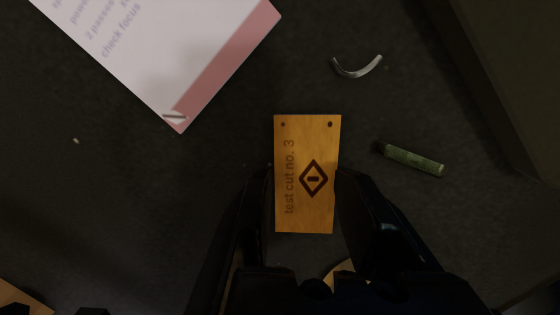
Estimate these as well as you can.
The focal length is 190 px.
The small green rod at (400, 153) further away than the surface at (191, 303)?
Yes
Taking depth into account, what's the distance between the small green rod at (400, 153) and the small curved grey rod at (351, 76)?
4.9 cm
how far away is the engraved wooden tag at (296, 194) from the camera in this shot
10.5 cm
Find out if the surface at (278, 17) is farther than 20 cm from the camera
No
